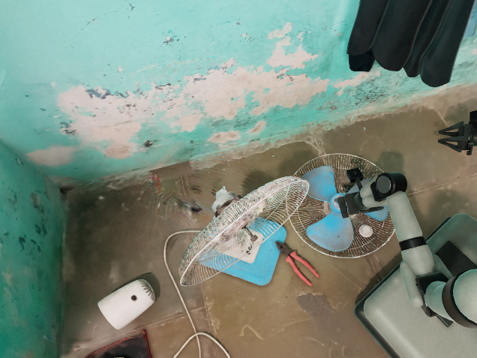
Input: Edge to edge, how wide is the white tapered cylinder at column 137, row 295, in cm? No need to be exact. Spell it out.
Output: Ten centimetres
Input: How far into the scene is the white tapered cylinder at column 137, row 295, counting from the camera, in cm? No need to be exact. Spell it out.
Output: One hundred six centimetres
